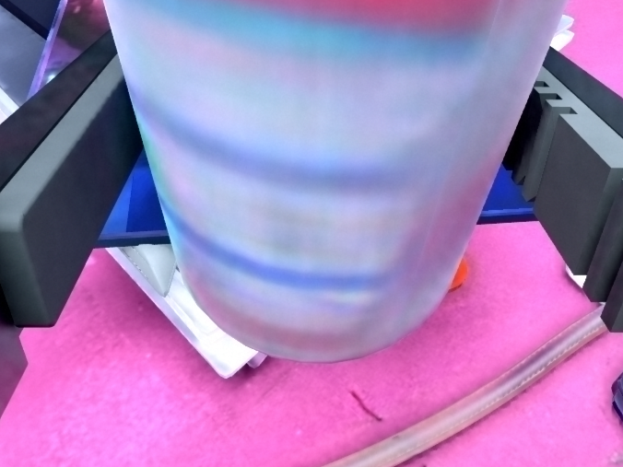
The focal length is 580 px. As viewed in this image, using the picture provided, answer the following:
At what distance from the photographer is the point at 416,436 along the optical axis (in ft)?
0.63

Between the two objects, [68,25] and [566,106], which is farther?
[68,25]

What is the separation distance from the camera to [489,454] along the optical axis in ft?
0.65

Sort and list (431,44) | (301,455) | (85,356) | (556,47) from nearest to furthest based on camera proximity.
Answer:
(431,44), (301,455), (85,356), (556,47)

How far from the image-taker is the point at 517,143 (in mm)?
73

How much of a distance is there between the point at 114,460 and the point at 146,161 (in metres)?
0.10

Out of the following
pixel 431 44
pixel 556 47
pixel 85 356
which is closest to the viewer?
pixel 431 44

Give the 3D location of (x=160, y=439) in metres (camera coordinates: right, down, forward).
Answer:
(-0.052, 0.071, 0.198)

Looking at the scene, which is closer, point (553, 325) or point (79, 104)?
point (79, 104)

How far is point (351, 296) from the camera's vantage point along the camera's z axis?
7.3 cm

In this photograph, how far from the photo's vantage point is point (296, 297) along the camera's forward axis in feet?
0.24

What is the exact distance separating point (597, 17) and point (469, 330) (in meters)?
0.26

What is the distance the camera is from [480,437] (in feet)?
0.66

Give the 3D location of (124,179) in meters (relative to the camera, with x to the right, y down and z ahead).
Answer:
(-0.023, -0.007, 0.070)

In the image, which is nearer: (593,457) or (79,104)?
(79,104)

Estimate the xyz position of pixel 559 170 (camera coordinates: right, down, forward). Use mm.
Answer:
(26, -7, 61)

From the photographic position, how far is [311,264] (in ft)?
0.22

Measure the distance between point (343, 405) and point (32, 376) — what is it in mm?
115

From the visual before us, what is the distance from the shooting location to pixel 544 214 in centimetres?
6.5

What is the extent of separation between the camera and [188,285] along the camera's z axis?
0.298 feet

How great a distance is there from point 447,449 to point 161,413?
100mm

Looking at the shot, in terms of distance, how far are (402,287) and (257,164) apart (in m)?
0.03

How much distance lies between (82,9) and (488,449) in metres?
0.22
